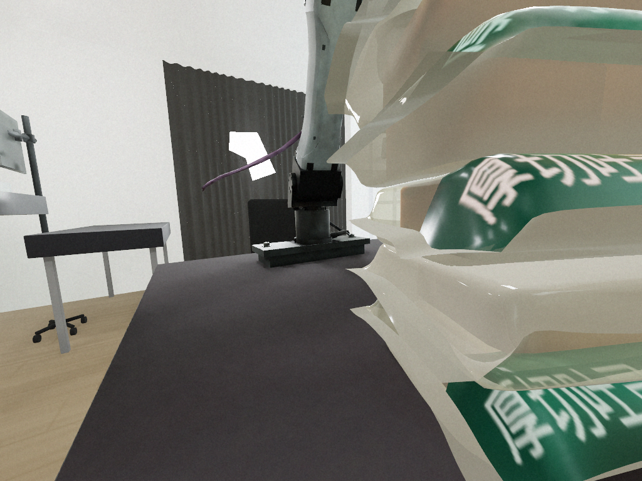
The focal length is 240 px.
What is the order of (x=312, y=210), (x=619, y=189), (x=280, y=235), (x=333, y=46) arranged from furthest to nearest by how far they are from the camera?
(x=280, y=235)
(x=312, y=210)
(x=333, y=46)
(x=619, y=189)

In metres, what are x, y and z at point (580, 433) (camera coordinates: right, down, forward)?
(0.067, 0.050, 0.063)

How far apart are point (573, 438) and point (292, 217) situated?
1394mm

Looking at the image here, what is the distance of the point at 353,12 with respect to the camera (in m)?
0.266

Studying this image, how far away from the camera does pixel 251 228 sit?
1317mm

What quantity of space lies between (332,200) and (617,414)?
376 millimetres

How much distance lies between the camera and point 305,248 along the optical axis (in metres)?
0.400

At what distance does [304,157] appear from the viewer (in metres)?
0.357

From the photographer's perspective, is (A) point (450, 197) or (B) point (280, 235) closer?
(A) point (450, 197)

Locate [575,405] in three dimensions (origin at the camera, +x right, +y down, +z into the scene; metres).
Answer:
(0.070, 0.045, 0.067)

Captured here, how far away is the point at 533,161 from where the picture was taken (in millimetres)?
65

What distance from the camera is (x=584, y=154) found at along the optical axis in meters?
0.073

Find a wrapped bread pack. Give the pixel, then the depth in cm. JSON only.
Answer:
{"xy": [462, 213], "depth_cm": 6.8}

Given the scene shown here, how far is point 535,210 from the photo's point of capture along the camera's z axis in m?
0.056

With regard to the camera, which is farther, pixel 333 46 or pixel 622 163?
pixel 333 46

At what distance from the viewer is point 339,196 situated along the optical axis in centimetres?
42.7

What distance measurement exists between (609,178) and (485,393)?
0.069 m
